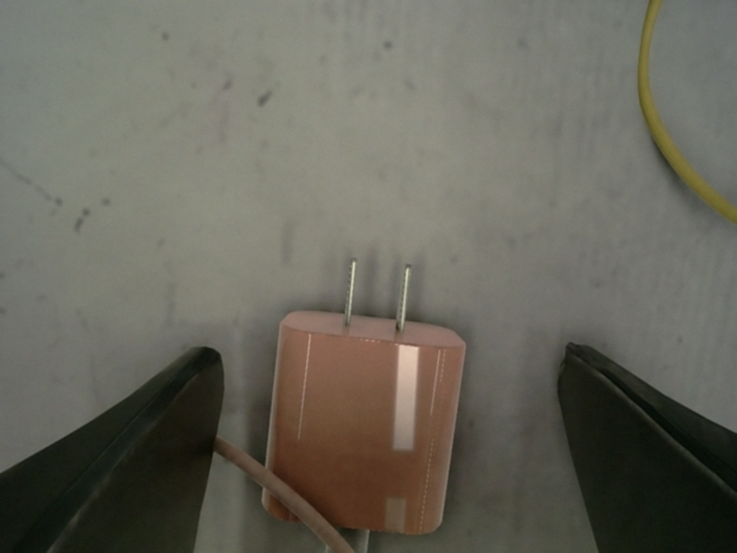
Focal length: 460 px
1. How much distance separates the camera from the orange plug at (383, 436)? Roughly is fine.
That's 10 centimeters.
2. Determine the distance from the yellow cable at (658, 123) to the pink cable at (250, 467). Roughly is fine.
Straight line: 13 centimeters.
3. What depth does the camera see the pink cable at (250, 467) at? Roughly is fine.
10 centimeters, roughly.
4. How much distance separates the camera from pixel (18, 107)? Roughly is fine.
12 centimeters, roughly.
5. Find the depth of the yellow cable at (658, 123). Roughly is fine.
Roughly 12 centimeters.
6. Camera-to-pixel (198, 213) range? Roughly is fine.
Roughly 12 centimeters.
